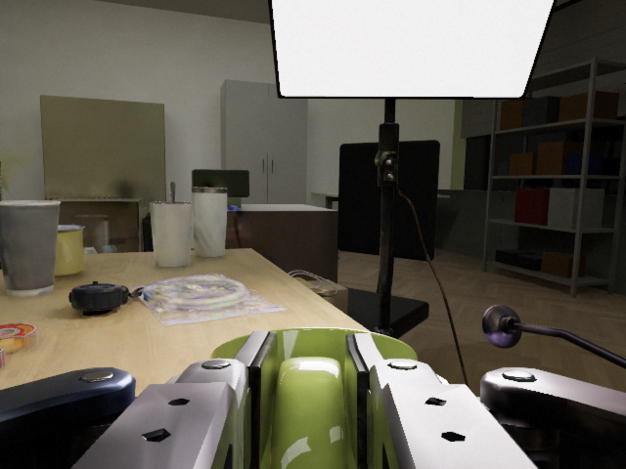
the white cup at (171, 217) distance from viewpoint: 0.853 m
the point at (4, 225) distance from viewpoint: 0.617 m
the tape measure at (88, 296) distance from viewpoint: 0.546 m
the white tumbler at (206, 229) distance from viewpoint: 0.984 m
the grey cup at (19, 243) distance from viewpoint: 0.624 m
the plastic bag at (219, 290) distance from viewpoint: 0.626 m
